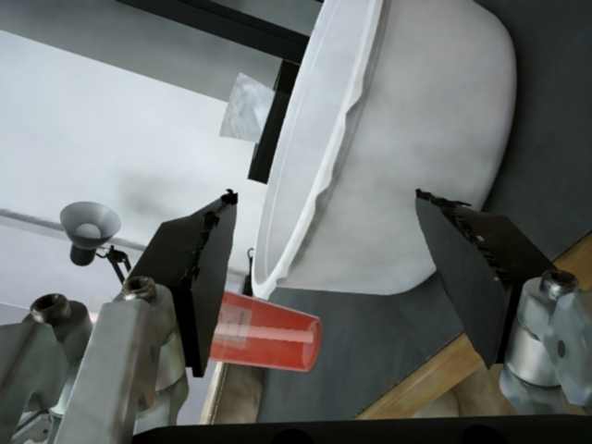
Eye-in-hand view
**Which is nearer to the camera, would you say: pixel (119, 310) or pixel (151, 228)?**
Pixel (119, 310).

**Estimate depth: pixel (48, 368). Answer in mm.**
59 millimeters.

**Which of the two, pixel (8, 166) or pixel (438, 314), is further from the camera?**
Pixel (8, 166).

